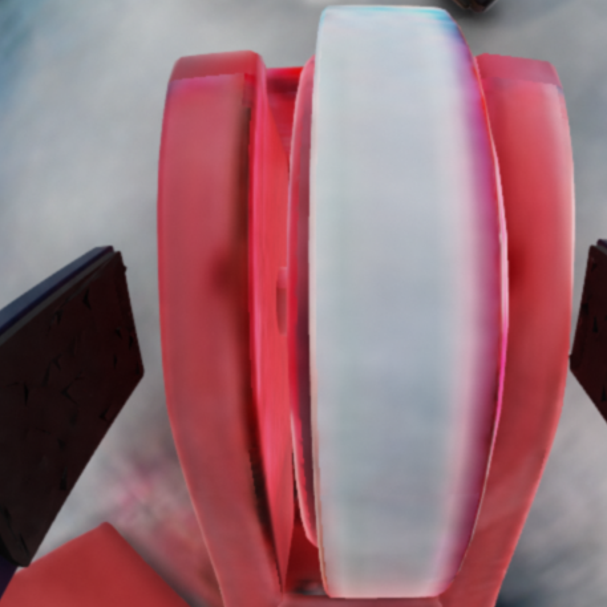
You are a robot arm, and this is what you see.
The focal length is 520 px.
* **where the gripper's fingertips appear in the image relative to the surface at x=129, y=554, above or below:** Above.
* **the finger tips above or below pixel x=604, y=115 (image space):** Below.
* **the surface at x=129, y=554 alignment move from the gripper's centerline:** Left: 3 inches; down: 4 inches.
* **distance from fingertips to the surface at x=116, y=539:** 4 inches.
